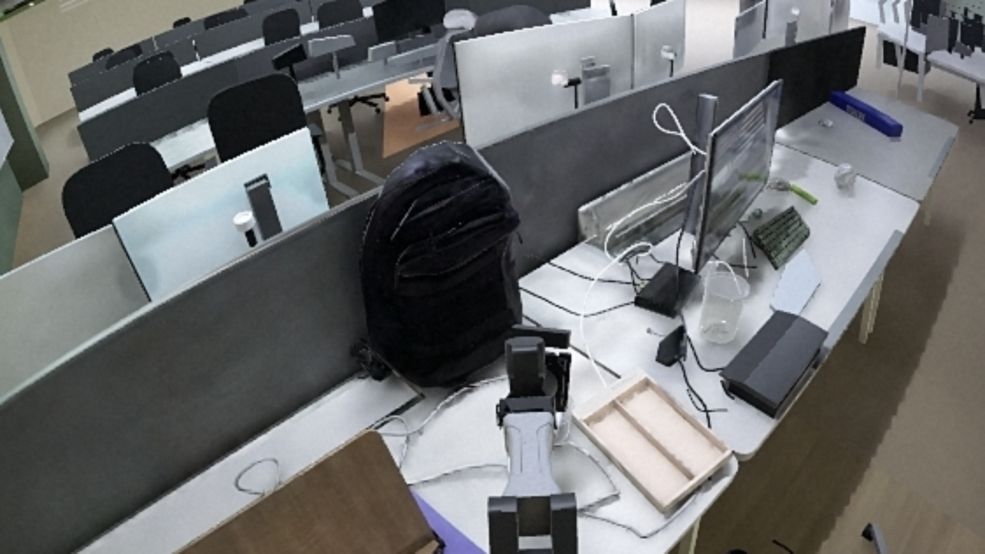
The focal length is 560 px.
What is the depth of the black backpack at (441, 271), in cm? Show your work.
Actual size ≈ 51.5 cm
Edges: (431, 387), (453, 142)
Apparent size = sqrt((453 - 431)^2 + (387 - 142)^2) = 246 px
Distance = focal length * actual size / apparent size = 560 * 51.5 / 246 = 117.2 cm
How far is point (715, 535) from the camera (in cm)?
161.3
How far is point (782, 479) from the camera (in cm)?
172.2
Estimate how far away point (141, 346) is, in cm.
89.7
